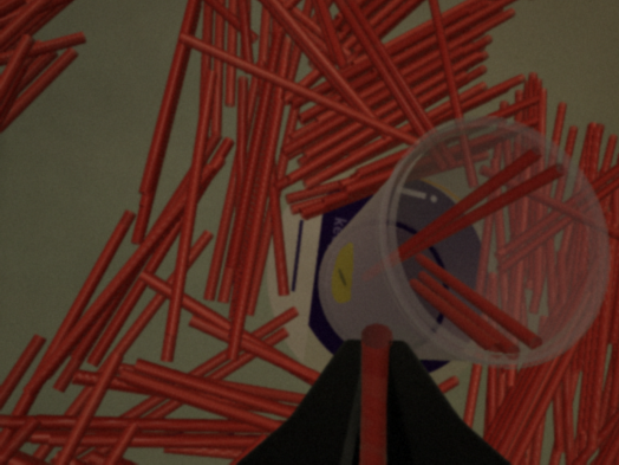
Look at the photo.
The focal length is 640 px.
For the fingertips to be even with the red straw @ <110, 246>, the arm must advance 165 mm.
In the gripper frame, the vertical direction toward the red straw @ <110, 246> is down.
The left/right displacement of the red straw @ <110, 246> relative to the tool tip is 122 mm to the left.
